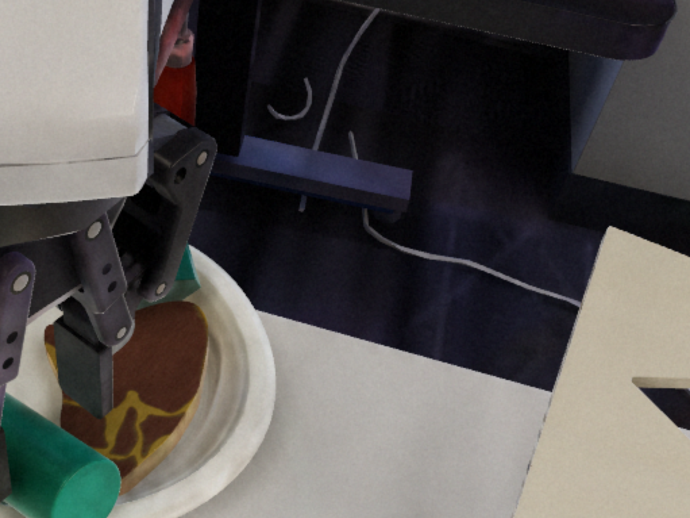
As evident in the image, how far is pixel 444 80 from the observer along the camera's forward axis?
1954 mm

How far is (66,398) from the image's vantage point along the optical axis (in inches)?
14.55

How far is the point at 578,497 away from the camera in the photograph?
23.6 centimetres

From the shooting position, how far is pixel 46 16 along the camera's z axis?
14.6 cm

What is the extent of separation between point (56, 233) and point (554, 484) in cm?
12.9

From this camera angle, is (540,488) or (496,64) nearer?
(540,488)

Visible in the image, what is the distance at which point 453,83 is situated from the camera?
1952 mm

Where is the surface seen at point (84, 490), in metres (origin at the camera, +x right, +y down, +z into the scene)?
(-0.083, 0.074, 0.318)

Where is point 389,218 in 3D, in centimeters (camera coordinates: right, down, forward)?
(7.1, -6.5, 161.7)

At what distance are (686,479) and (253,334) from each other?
20.1 centimetres

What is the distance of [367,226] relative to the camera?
5.263ft

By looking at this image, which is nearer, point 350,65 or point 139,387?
point 139,387

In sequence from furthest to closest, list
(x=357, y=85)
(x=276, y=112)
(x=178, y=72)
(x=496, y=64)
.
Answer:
(x=496, y=64) > (x=357, y=85) > (x=276, y=112) > (x=178, y=72)

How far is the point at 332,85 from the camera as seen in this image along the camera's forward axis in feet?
6.11

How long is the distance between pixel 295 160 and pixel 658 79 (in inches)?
21.86

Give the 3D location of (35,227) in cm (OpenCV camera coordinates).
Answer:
(-6.8, -0.7, 22.0)

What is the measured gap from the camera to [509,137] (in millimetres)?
1859

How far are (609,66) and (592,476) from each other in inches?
55.43

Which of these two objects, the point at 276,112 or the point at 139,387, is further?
the point at 276,112

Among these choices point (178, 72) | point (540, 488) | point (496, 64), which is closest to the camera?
point (540, 488)

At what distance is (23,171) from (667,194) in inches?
63.03

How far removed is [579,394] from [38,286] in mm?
146

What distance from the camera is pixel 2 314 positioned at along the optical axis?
9.88 inches
